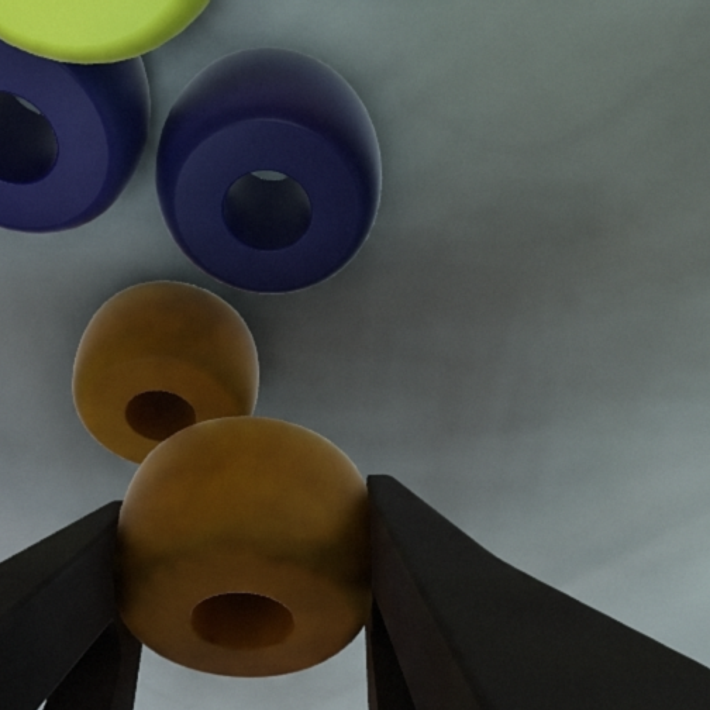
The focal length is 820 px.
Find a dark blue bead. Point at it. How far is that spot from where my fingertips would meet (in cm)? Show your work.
Where the fingertips would meet: pixel (253, 533), depth: about 9.7 cm
Dark blue bead: pixel (276, 111), depth: about 9.1 cm
Forward = object depth - fingertip depth = 9.1 - 9.7 = -0.6 cm
Right of the fingertips: about 0.3 cm
Down from the fingertips: about -4.7 cm
Total distance = sqrt(forward^2 + right^2 + down^2) = sqrt((-0.6)^2 + 0.3^2 + (-4.7)^2) = 4.7 cm
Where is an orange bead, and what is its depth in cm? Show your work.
Location: (159, 328)
Opposite edges: (74, 401), (247, 327)
Size in the image = sqrt((247 - 74)^2 + (401 - 327)^2) = 188 px
True size: about 2.8 cm
Distance = focal length * true size / size in the image = 820 * 2.8 / 188 = 12.2 cm
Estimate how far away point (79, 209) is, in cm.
9.8
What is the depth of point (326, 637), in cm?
8.5
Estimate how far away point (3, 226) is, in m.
0.100
